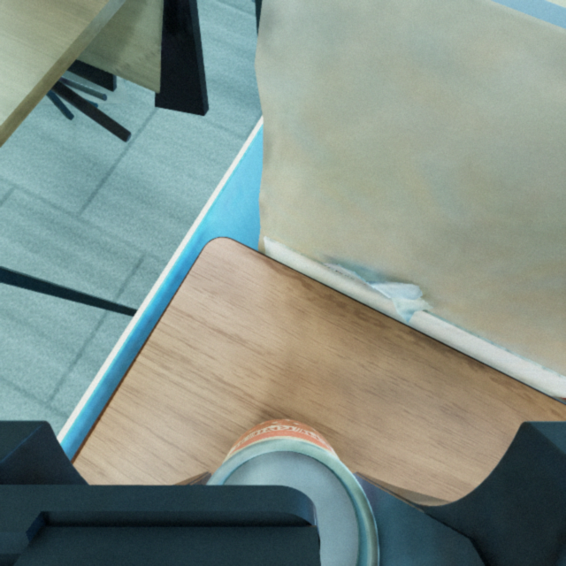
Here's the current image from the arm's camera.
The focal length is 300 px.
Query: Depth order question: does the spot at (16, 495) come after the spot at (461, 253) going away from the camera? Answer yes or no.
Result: No.
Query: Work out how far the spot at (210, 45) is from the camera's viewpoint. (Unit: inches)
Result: 44.4 in.
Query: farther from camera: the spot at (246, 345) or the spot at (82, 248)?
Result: The spot at (82, 248).
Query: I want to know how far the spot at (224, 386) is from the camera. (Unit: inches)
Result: 7.5 in.
